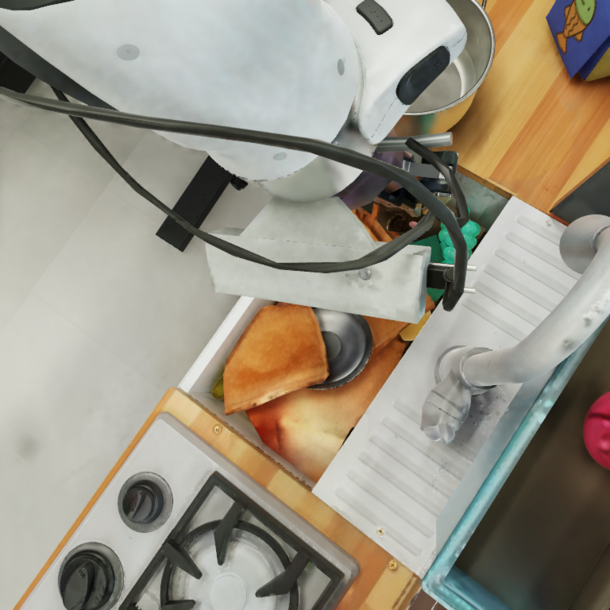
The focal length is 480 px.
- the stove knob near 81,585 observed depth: 40.0 centimetres
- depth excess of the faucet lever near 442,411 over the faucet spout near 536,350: 13.3 centimetres
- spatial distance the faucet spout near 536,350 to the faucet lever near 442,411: 14.5 centimetres
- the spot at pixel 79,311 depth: 110.8 centimetres
